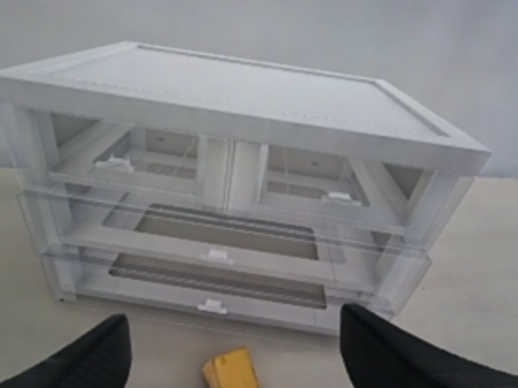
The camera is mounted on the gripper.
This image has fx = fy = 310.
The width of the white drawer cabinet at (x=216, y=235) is 355 millimeters.
